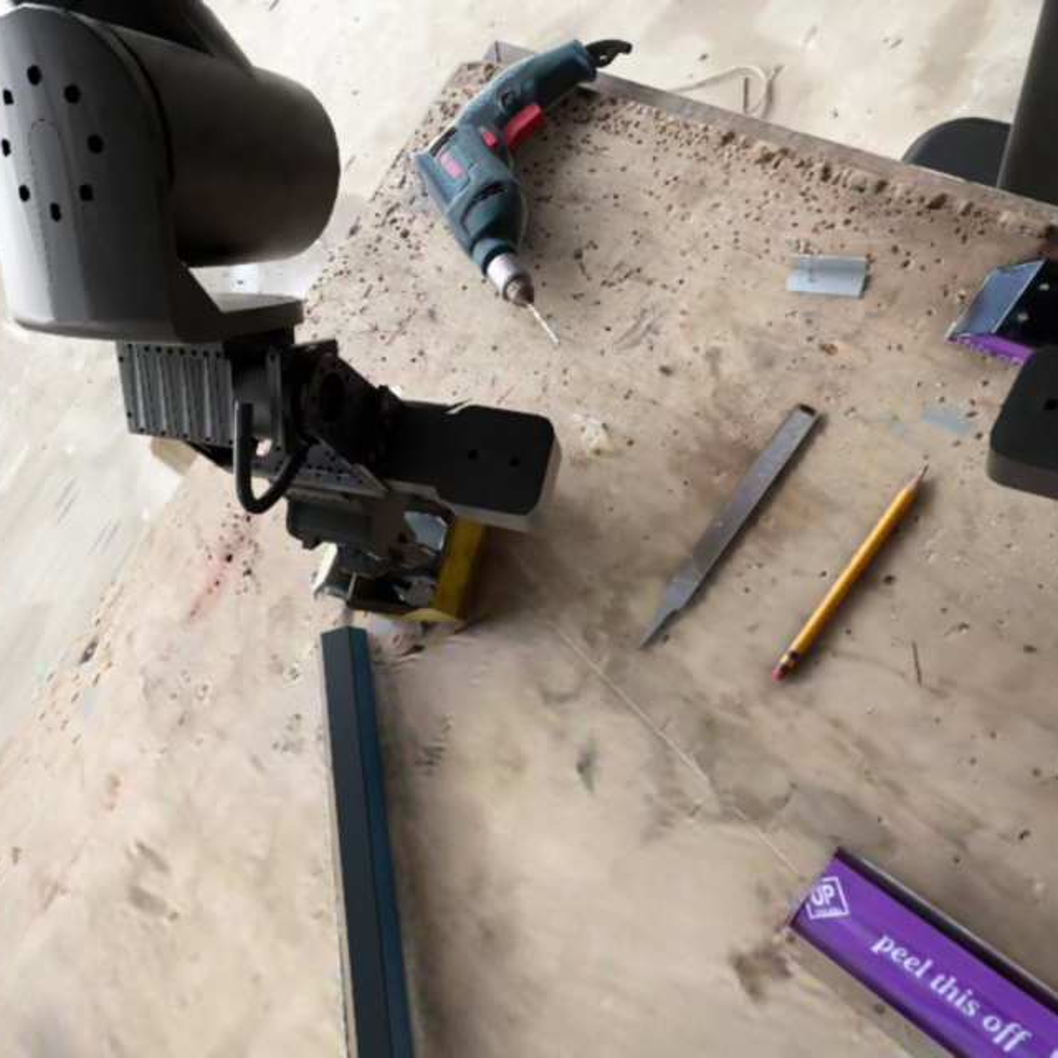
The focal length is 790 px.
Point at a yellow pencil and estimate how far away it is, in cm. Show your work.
Position in the image: (908, 496)
Opposite edges: (775, 679), (928, 464)
Size in pixels = √((928 - 775)² + (679 - 464)²) = 264 px
Physical size ≈ 15.7 cm
Depth = focal length · physical size / size in pixels = 790 · 15.7 / 264 = 47.0 cm
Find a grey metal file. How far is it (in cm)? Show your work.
Position in the image: (718, 529)
Opposite edges: (637, 649), (809, 406)
Size in pixels = √((809 - 637)² + (649 - 406)²) = 298 px
Physical size ≈ 19.2 cm
Depth = focal length · physical size / size in pixels = 790 · 19.2 / 298 = 50.9 cm
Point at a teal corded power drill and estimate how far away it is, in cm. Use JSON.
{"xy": [471, 189], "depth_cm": 61.2}
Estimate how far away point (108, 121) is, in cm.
23.9
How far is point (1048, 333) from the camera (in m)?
0.439
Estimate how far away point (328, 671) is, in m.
0.589
